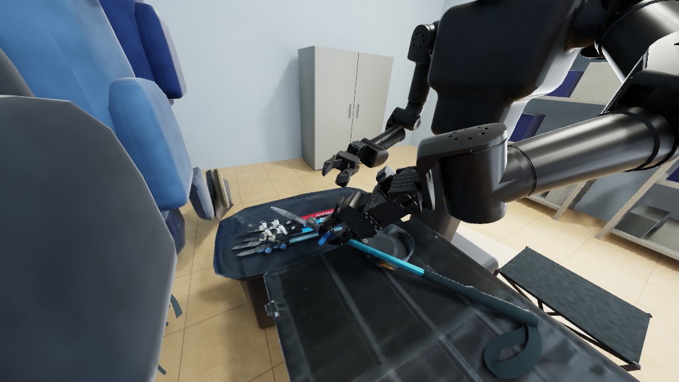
Which lies at the greater depth: the spot at pixel 454,225 or the spot at pixel 476,281?
(a) the spot at pixel 476,281
(b) the spot at pixel 454,225
(b) the spot at pixel 454,225
Estimate depth: the spot at pixel 564,281.
(a) 77 cm
(b) 14 cm
(c) 44 cm
(d) 25 cm
(a) 77 cm
Can you tell how far the spot at pixel 230,206 is from the camera?
(a) 105 cm
(b) 235 cm
(c) 70 cm
(d) 157 cm
(d) 157 cm
